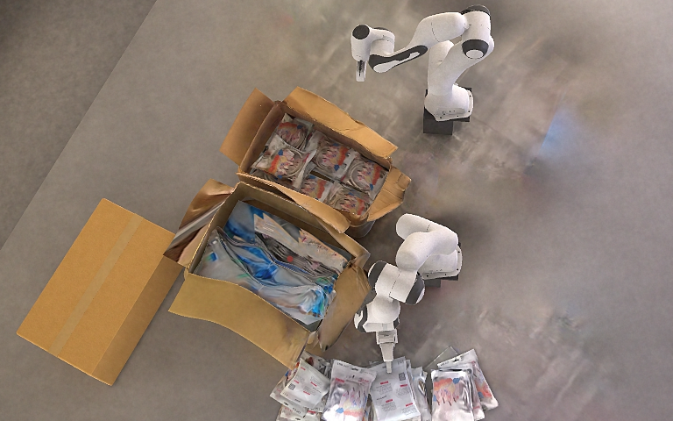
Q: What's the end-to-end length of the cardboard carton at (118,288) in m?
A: It measures roughly 0.70 metres.
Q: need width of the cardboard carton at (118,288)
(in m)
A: Probably around 0.48 metres.
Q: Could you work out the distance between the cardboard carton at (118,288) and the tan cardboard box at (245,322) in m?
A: About 0.60 metres.
